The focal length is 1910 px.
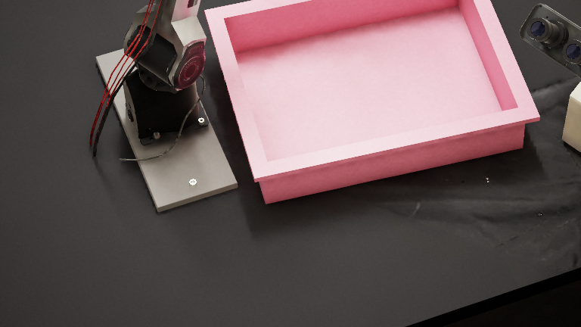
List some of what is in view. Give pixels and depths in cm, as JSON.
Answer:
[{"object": "tub", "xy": [392, 74], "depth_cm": 260.4}]

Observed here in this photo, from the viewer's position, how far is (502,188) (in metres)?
2.48

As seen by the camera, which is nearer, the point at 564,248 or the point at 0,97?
the point at 564,248

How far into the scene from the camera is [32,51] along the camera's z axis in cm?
265.8

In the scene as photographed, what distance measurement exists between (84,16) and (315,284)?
56.9 centimetres

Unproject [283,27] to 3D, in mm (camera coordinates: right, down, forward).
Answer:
(-10, -187, 2624)

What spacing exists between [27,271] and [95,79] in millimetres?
327

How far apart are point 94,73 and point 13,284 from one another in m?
0.36

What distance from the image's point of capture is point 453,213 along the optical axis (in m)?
2.46

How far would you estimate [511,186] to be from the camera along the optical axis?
8.146 ft

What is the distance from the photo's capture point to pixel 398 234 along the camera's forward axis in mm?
2442

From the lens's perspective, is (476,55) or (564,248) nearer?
(564,248)

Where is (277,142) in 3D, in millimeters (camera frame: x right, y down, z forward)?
(-18, -28, 2537)

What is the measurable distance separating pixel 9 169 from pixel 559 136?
0.73 meters

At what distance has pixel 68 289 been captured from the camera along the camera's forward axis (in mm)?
2408

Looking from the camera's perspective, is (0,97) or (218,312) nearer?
(218,312)

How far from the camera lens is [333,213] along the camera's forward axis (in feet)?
8.09

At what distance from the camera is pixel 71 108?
2592mm
